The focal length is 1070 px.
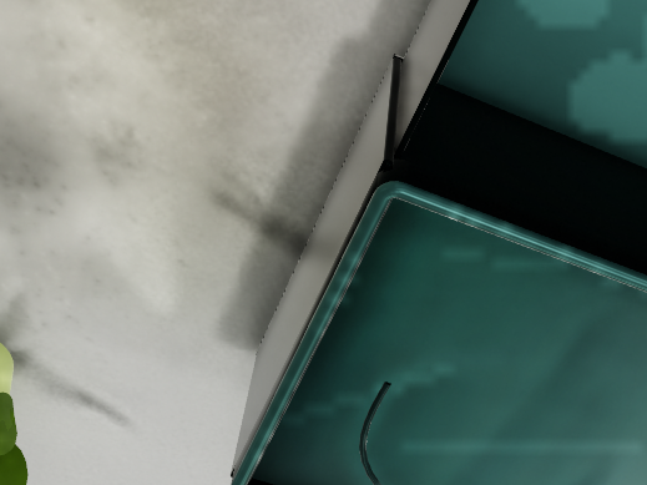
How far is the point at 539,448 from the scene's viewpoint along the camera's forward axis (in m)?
0.348

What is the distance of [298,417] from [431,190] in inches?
3.92

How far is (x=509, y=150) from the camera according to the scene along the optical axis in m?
0.329

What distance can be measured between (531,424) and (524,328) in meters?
0.041

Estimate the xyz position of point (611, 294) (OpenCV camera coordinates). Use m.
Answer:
(0.085, 0.015, 0.309)

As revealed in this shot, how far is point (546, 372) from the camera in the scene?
328 mm

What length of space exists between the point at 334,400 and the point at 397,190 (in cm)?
8.8

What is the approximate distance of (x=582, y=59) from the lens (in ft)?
1.102

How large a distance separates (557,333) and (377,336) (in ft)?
0.180

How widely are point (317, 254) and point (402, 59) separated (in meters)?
0.069

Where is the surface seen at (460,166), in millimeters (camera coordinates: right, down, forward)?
(40, -22, 310)

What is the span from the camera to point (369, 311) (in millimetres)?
321

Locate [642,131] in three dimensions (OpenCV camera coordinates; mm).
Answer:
(106, -37, 349)

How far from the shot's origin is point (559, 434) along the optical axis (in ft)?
1.127

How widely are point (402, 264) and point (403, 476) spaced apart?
0.090 m

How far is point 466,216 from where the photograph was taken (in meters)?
0.289

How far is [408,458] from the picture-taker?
35.6 centimetres

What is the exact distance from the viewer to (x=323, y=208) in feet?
1.251
